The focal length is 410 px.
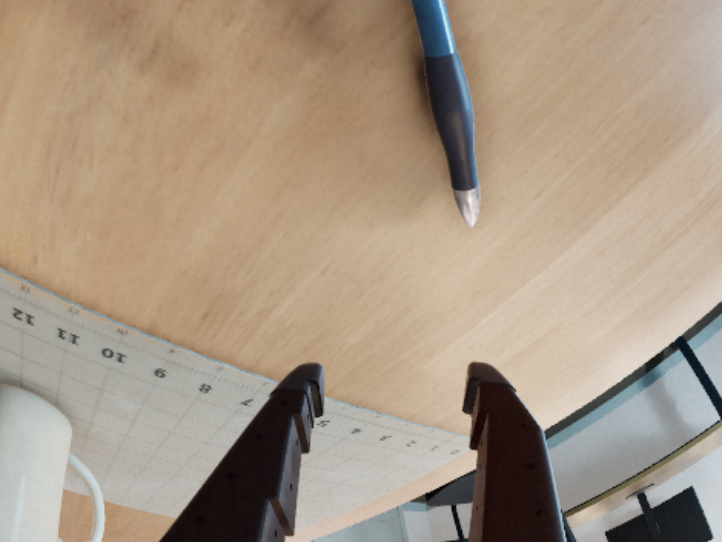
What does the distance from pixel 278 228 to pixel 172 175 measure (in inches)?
1.64

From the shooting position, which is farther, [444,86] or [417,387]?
[417,387]

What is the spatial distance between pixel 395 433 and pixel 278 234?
173 mm

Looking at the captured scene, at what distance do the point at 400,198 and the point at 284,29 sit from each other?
0.069 metres

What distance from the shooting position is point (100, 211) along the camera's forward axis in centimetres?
12.5

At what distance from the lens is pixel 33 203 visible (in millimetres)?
116

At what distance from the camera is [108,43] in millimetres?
89

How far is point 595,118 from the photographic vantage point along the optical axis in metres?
0.125

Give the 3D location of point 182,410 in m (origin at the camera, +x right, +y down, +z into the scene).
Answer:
(-0.103, 0.079, 0.208)

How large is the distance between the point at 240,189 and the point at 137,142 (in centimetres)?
3.8

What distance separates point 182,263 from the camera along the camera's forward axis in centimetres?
14.6

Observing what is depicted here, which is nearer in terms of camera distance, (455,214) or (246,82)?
(246,82)

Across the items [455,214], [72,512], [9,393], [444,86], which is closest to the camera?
[444,86]

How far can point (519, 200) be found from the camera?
0.147 m

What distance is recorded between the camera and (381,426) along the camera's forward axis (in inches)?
9.66

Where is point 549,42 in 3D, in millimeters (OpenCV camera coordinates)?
(59, -73, 106)

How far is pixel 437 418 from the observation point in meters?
0.255
